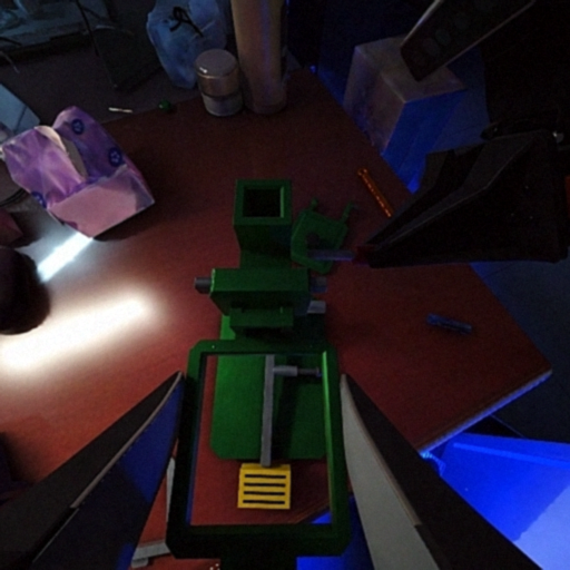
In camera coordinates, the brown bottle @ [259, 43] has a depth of 13 in.
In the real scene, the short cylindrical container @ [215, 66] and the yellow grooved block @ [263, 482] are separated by 19 in, point to point.
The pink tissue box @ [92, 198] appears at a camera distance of 11 in.
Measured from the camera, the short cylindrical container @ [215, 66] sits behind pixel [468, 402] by 4 in.
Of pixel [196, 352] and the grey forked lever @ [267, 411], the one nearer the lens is pixel [196, 352].
